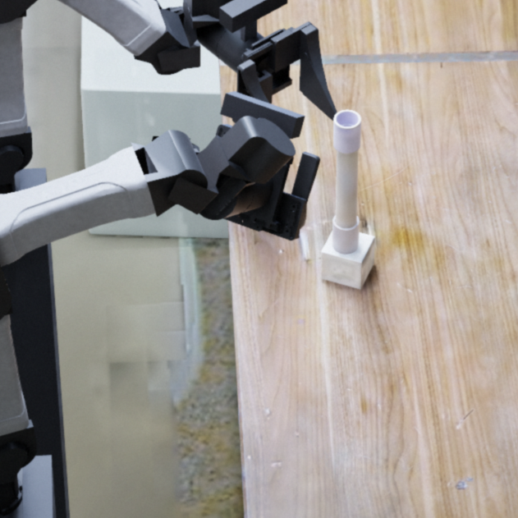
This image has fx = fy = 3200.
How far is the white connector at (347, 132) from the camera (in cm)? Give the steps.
Real size: about 5.4 cm
Opposite edges: (347, 110), (347, 154)
Size in the image = 154 - 110 = 44 px
Depth = focal length * real size / size in the image = 3200 * 5.4 / 44 = 392.7 cm
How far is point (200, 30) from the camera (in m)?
4.04
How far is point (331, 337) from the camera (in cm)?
400.0
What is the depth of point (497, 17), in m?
4.44
